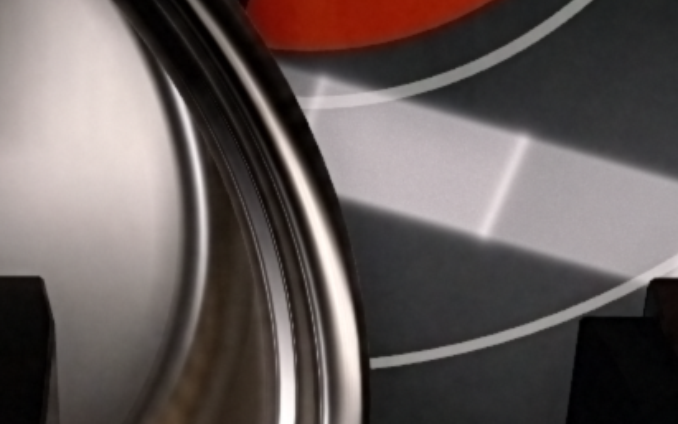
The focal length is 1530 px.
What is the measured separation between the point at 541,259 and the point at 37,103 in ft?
0.142

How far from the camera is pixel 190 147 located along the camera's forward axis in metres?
0.119

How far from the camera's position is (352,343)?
0.305ft

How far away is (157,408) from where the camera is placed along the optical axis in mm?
129

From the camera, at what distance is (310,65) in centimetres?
11.9

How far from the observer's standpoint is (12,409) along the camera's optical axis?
0.213 feet

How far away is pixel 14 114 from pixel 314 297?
3.7 centimetres

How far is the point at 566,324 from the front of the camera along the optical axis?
13.0cm

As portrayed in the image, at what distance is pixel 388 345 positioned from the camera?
0.426ft

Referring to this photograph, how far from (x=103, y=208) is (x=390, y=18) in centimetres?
2.7

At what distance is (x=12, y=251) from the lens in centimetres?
12.2

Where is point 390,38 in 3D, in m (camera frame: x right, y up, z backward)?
(0.004, 0.013, -0.118)

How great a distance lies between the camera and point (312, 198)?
89 mm

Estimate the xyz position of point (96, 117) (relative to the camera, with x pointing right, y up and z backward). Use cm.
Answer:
(-1.9, 0.7, -11.8)

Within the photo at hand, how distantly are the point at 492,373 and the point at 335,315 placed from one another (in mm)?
43

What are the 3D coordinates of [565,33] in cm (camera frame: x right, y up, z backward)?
(1.7, 1.4, -11.9)
